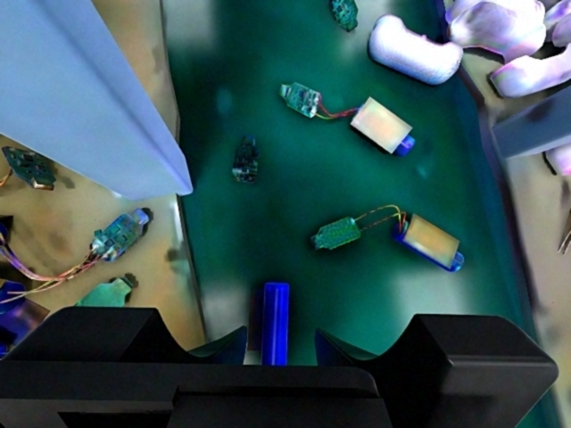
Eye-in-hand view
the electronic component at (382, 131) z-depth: 20.9 cm
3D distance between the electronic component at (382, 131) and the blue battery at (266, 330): 19.0 cm
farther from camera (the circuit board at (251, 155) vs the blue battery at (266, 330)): the circuit board
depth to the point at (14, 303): 15.2 cm
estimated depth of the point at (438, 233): 19.8 cm
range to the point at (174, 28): 21.7 cm
